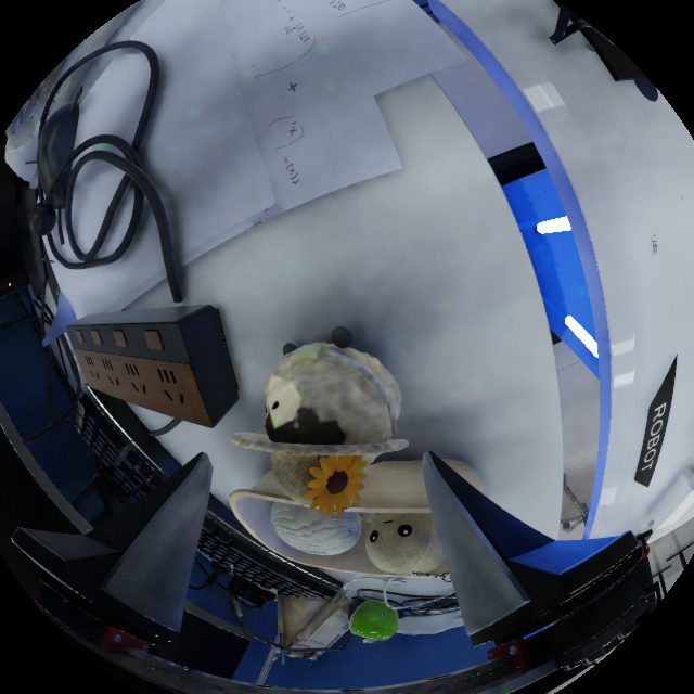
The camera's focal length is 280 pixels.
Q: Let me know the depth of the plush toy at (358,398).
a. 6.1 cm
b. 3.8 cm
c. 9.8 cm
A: c
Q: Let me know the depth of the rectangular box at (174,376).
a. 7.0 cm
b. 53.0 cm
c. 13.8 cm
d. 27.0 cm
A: c
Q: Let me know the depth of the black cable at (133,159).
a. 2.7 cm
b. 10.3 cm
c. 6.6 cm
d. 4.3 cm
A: b
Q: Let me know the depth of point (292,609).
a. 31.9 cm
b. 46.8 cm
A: a
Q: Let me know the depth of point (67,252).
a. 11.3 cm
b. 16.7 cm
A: b
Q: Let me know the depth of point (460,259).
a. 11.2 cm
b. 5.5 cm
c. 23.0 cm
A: a
